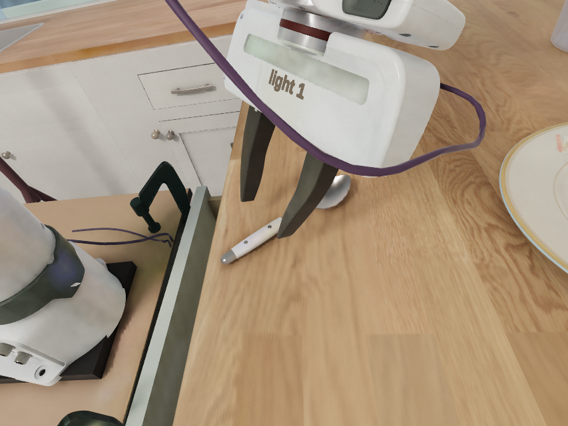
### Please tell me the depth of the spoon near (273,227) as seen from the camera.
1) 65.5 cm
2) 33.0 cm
2

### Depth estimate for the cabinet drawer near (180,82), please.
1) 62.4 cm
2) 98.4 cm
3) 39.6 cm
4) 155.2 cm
2

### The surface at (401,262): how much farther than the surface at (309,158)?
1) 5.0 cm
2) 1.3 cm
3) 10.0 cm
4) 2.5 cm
1

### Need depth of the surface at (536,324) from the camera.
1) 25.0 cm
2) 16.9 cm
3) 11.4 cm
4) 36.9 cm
1

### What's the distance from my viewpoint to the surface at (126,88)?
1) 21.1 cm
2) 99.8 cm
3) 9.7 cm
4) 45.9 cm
2

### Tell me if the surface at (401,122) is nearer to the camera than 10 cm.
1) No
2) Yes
1

